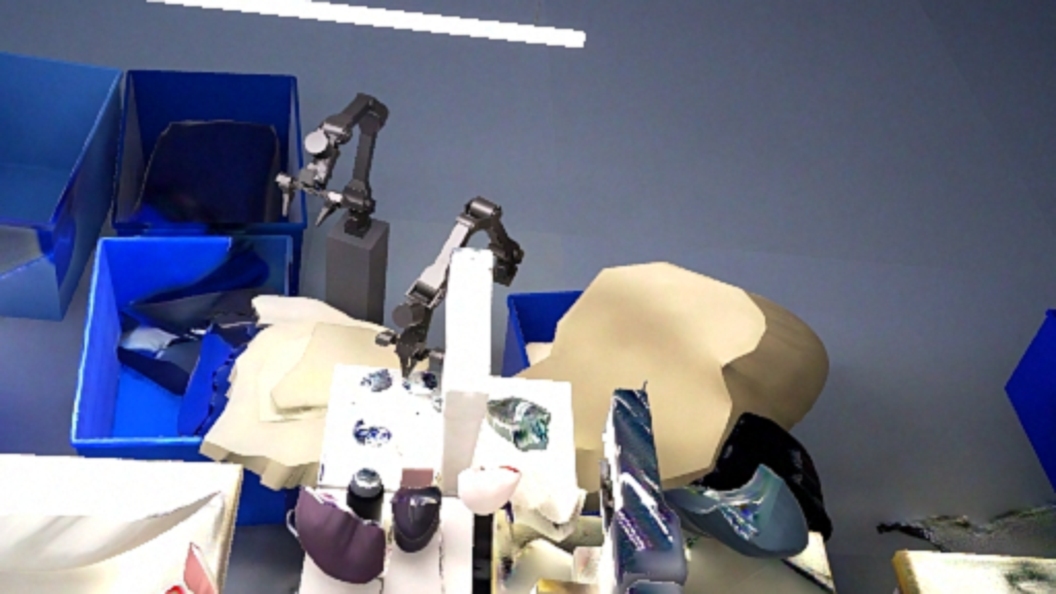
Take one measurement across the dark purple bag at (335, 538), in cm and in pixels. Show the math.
Physical span: about 14.4 cm
Endpoints: (319, 567), (352, 510)
Span in pixels = sqrt((352 - 319)^2 + (567 - 510)^2) = 66 px
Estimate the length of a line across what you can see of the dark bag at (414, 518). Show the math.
Physical span: about 9.6 cm
Endpoints: (394, 521), (438, 516)
Span in pixels = sqrt((438 - 394)^2 + (521 - 516)^2) = 44 px
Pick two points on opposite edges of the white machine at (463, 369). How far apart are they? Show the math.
Physical span: about 57.7 cm
Endpoints: (448, 492), (478, 249)
Span in pixels = sqrt((478 - 448)^2 + (492 - 249)^2) = 245 px
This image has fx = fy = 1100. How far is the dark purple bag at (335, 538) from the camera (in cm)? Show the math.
Depth = focal length * physical span / span in pixels = 1100 * 14.4 / 66 = 240.0 cm
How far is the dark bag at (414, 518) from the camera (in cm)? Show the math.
Depth = focal length * physical span / span in pixels = 1100 * 9.6 / 44 = 240.0 cm
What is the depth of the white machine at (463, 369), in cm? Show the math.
Depth = focal length * physical span / span in pixels = 1100 * 57.7 / 245 = 259.1 cm
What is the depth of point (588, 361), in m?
3.365
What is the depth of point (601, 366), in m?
3.356
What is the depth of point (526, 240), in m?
4.522
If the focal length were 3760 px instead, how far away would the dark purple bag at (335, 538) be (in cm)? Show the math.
Depth = focal length * physical span / span in pixels = 3760 * 14.4 / 66 = 820.4 cm
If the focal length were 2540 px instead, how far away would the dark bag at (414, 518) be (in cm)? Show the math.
Depth = focal length * physical span / span in pixels = 2540 * 9.6 / 44 = 554.2 cm
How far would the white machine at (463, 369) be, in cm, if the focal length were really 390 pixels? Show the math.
Depth = focal length * physical span / span in pixels = 390 * 57.7 / 245 = 91.8 cm
